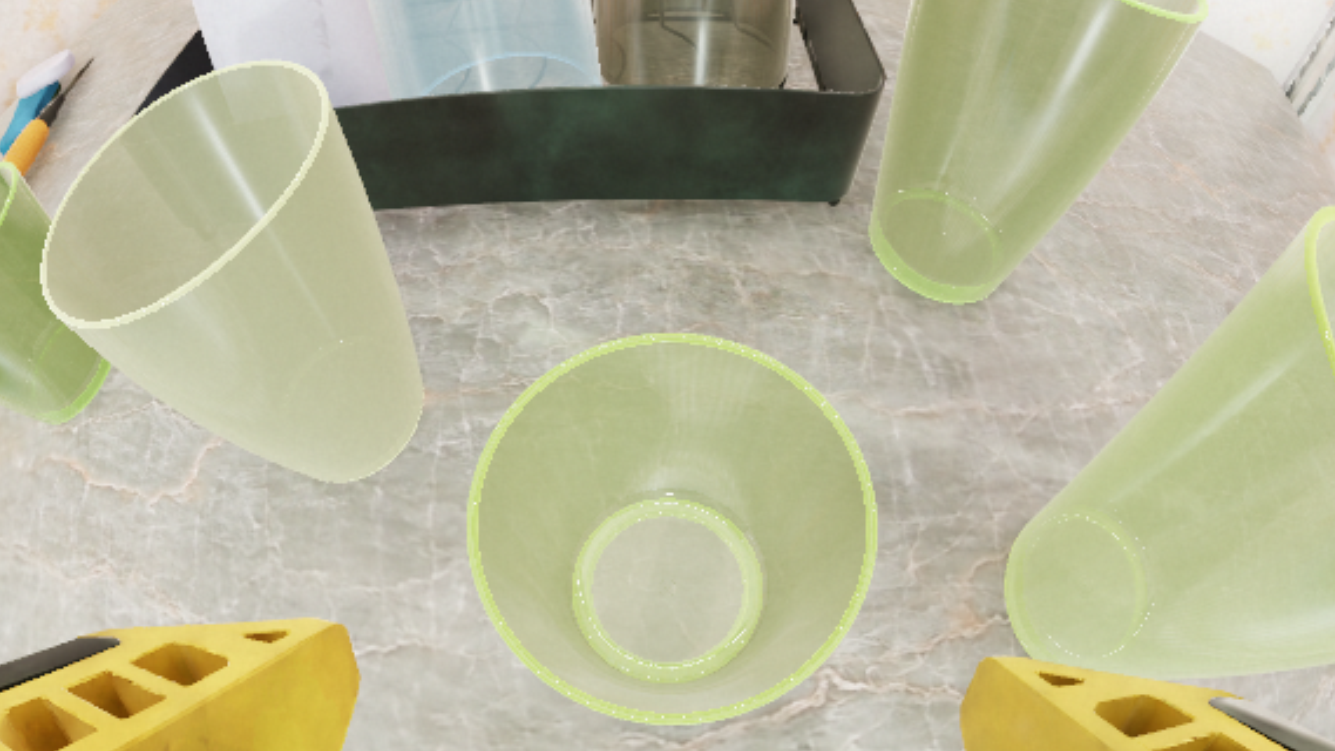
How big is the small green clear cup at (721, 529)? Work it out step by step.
Physical span: about 7.4 cm
Endpoints: (467, 529), (876, 529)
Span in pixels = 876 - 467 = 409 px
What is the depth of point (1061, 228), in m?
0.257
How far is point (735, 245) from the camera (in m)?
0.244
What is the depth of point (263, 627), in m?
0.073
